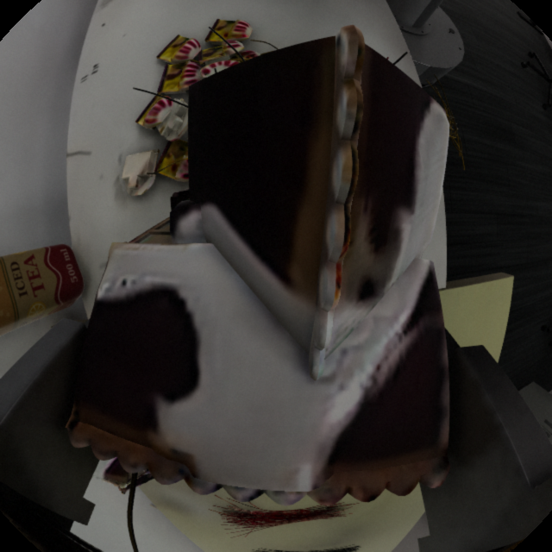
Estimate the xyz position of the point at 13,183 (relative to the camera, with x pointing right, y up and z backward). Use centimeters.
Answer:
(-31.4, 11.1, -16.3)

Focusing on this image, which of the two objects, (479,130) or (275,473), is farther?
(479,130)

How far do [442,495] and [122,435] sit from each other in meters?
0.053

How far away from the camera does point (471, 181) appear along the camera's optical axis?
0.913 m

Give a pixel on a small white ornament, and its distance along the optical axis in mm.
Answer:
[138,169], 179 mm

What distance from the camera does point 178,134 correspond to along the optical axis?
16.7 cm

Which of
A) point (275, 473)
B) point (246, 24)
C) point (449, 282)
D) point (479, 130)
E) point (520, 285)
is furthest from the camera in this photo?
point (520, 285)

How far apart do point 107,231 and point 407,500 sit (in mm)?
678

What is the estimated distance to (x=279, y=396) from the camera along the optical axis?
1.17 inches

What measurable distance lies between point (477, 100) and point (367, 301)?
167.6 cm

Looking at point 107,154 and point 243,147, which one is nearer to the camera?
point 243,147

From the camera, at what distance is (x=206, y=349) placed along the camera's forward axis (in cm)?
3.3

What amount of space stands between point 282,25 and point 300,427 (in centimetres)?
31.3

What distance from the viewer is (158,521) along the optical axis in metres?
0.290

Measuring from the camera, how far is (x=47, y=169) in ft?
0.722

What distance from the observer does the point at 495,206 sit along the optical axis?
938 millimetres

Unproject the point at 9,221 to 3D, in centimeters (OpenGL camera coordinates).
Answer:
(-30.9, 6.4, -16.5)

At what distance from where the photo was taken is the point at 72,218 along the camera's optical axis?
0.200 meters
